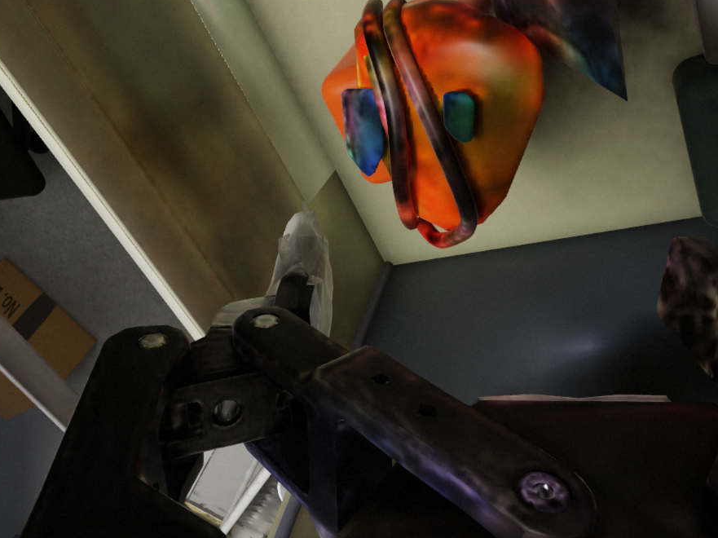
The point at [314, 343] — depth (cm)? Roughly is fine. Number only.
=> 11
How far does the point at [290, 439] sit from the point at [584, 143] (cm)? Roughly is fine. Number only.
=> 30
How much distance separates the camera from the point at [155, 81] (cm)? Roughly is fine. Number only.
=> 29
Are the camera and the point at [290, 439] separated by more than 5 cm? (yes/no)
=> Yes
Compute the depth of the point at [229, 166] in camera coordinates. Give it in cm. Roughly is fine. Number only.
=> 32
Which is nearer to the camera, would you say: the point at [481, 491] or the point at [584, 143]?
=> point at [481, 491]
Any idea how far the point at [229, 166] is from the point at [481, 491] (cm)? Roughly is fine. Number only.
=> 27
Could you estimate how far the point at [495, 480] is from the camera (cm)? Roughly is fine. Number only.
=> 7
